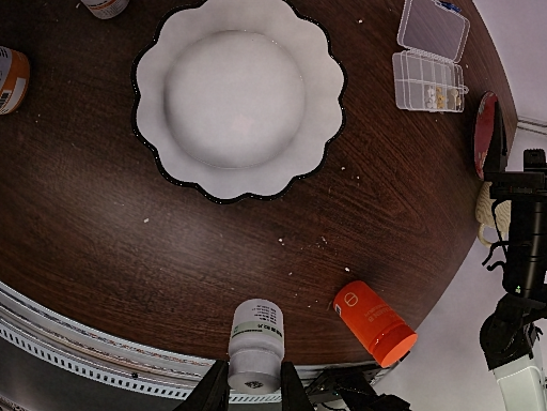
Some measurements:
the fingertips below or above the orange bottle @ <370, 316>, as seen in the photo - below
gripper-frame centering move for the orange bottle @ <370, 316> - 4.5 in right, then 3.0 in down
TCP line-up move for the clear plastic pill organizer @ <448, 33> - 8.7 in right, then 9.8 in up
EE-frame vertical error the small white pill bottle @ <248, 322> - 0.6 in up
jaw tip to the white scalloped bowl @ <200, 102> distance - 6.7 in
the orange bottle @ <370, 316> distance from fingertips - 7.0 in
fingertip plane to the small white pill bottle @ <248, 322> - 0.8 in
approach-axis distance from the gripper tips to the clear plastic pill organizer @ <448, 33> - 6.5 in
